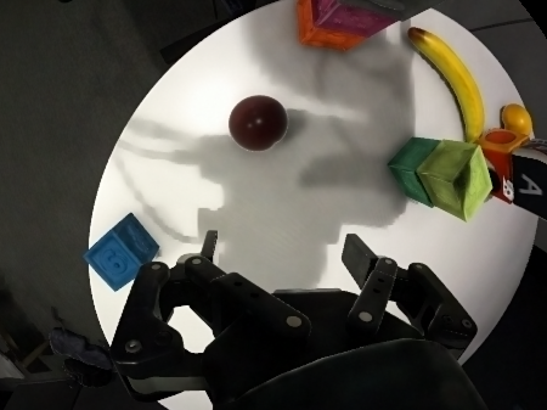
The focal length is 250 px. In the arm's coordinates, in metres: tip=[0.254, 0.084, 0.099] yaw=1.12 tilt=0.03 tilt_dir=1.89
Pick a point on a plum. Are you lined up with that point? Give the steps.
Plum: pixel (265, 129)
Going straight down, the gripper lands at: (263, 197)
Gap right in the picture ≈ -0.008 m
Gap up in the picture ≈ 0.073 m
Picture right, in the arm's axes = (cos(yaw), sin(yaw)) = (cos(1.12), sin(1.12)) = (0.436, 0.900)
Picture up, in the arm's axes = (-sin(yaw), cos(yaw)) = (-0.900, 0.436)
Move = gap right × picture right + gap up × picture up = -0.008 × (0.436, 0.900) + 0.073 × (-0.900, 0.436) = (-0.069, 0.025) m
Target = tip + move = (0.254, 0.084) + (-0.069, 0.025) = (0.185, 0.109) m
Length of the move = √((-0.069)² + 0.025²) = 0.073 m
Lined up (within 0.02 m)? 0.073 ≥ 0.02, so no
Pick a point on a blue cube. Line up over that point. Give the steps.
Blue cube: pixel (127, 253)
Going straight down, the gripper lands at: (263, 197)
Gap right in the picture ≈ -0.138 m
Gap up in the picture ≈ -0.043 m
Picture right, in the arm's axes = (cos(yaw), sin(yaw)) = (cos(1.12), sin(1.12)) = (0.436, 0.900)
Picture up, in the arm's axes = (-sin(yaw), cos(yaw)) = (-0.900, 0.436)
Move = gap right × picture right + gap up × picture up = -0.138 × (0.436, 0.900) + (-0.043) × (-0.900, 0.436) = (-0.021, -0.143) m
Target = tip + move = (0.254, 0.084) + (-0.021, -0.143) = (0.233, -0.059) m
Length of the move = √((-0.021)² + (-0.143)²) = 0.145 m
Already lined up (within 0.02 m)? 0.145 ≥ 0.02, so no
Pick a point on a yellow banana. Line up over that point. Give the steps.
Yellow banana: pixel (451, 73)
Going straight down, the gripper lands at: (263, 197)
Gap right in the picture ≈ 0.226 m
Gap up in the picture ≈ 0.184 m
Picture right, in the arm's axes = (cos(yaw), sin(yaw)) = (cos(1.12), sin(1.12)) = (0.436, 0.900)
Picture up, in the arm's axes = (-sin(yaw), cos(yaw)) = (-0.900, 0.436)
Move = gap right × picture right + gap up × picture up = 0.226 × (0.436, 0.900) + 0.184 × (-0.900, 0.436) = (-0.067, 0.284) m
Target = tip + move = (0.254, 0.084) + (-0.067, 0.284) = (0.187, 0.368) m
Length of the move = √((-0.067)² + 0.284²) = 0.292 m
Already lined up (within 0.02 m)? 0.292 ≥ 0.02, so no
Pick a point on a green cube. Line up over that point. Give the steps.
Green cube: pixel (418, 155)
Going straight down, the gripper lands at: (263, 197)
Gap right in the picture ≈ 0.166 m
Gap up in the picture ≈ 0.068 m
Picture right, in the arm's axes = (cos(yaw), sin(yaw)) = (cos(1.12), sin(1.12)) = (0.436, 0.900)
Picture up, in the arm's axes = (-sin(yaw), cos(yaw)) = (-0.900, 0.436)
Move = gap right × picture right + gap up × picture up = 0.166 × (0.436, 0.900) + 0.068 × (-0.900, 0.436) = (0.011, 0.179) m
Target = tip + move = (0.254, 0.084) + (0.011, 0.179) = (0.265, 0.263) m
Length of the move = √(0.011² + 0.179²) = 0.179 m
Already lined up (within 0.02 m)? 0.179 ≥ 0.02, so no
